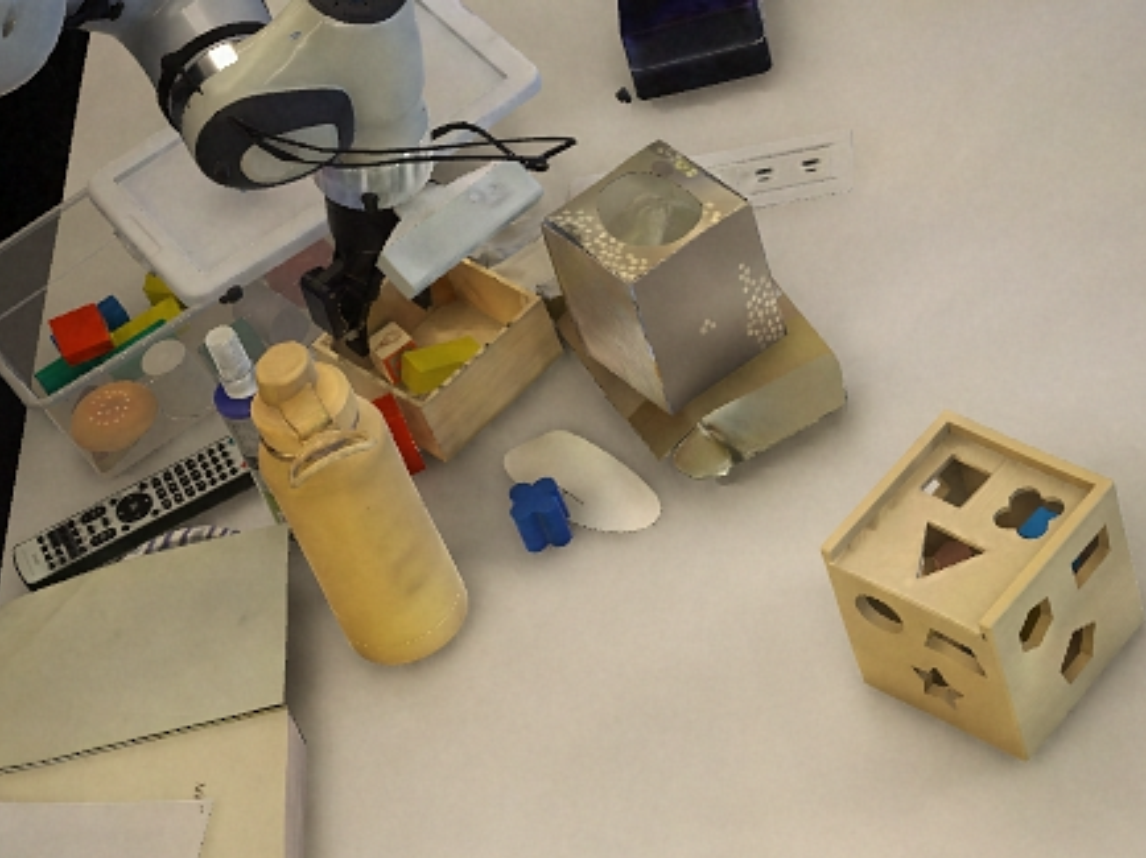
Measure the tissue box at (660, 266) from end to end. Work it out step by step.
True size ≈ 16.8 cm
Edge pixels: (599, 179), (733, 371)
Apparent size = √((733 - 599)² + (371 - 179)²) = 234 px
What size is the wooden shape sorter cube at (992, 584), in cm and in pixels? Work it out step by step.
True size ≈ 19.7 cm
Edge pixels: (874, 488), (1100, 672)
Apparent size = √((1100 - 874)² + (672 - 488)²) = 291 px
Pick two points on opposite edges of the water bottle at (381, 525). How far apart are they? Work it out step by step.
True size ≈ 9.0 cm
Edge pixels: (309, 562), (424, 504)
Apparent size = √((424 - 309)² + (562 - 504)²) = 129 px
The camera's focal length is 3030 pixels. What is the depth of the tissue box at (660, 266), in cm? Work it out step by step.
Distance = focal length · true size / apparent size = 3030 · 16.8 / 234 = 217.5 cm
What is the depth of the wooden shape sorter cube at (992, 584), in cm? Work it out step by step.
Distance = focal length · true size / apparent size = 3030 · 19.7 / 291 = 205.1 cm
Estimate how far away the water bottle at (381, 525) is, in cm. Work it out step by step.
Distance = focal length · true size / apparent size = 3030 · 9.0 / 129 = 211.4 cm
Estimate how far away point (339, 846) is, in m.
2.089
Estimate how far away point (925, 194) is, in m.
2.360
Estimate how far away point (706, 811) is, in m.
2.031
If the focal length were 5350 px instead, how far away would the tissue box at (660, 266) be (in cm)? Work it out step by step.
Distance = focal length · true size / apparent size = 5350 · 16.8 / 234 = 384.1 cm
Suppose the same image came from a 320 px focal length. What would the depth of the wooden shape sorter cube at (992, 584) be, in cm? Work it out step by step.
Distance = focal length · true size / apparent size = 320 · 19.7 / 291 = 21.7 cm
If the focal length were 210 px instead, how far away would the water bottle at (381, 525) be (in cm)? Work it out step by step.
Distance = focal length · true size / apparent size = 210 · 9.0 / 129 = 14.7 cm
